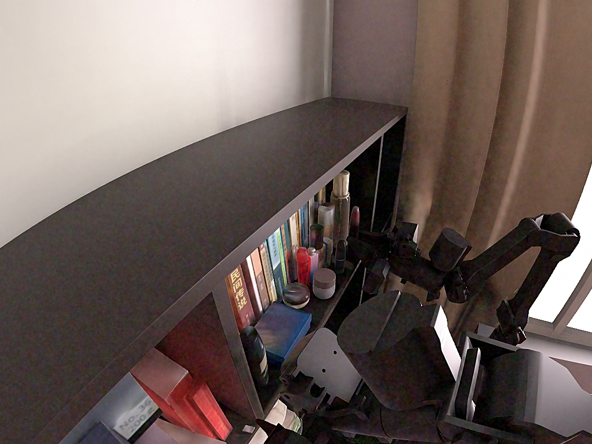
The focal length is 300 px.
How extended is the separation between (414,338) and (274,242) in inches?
12.42

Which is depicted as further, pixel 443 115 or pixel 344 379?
pixel 443 115

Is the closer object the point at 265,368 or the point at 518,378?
the point at 518,378

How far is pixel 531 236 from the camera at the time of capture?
0.429m

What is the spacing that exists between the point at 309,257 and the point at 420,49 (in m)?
0.567

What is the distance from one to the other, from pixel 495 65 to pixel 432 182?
0.353 metres

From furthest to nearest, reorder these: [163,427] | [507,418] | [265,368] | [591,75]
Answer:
[591,75] → [265,368] → [163,427] → [507,418]

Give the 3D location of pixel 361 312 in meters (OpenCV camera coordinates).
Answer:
(0.043, 0.060, 0.191)

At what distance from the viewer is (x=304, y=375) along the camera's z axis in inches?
8.15

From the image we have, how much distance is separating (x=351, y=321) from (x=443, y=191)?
72.8 centimetres

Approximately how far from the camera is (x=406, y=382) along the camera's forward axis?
15.1 cm

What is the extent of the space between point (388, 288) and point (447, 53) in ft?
2.471

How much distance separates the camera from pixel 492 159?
25.56 inches

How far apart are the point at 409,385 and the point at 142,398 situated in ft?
0.661

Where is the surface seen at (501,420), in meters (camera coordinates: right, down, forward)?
(0.119, 0.118, 0.122)

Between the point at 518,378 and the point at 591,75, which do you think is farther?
the point at 591,75

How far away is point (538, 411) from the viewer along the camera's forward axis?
0.110 m

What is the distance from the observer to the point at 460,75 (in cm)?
62.3

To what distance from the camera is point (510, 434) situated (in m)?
0.112

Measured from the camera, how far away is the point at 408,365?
0.487 feet

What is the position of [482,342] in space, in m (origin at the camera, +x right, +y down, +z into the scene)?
(0.131, 0.086, 0.174)

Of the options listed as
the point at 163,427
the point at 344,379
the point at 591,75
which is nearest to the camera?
the point at 344,379

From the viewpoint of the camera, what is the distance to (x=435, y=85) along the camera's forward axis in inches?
24.33
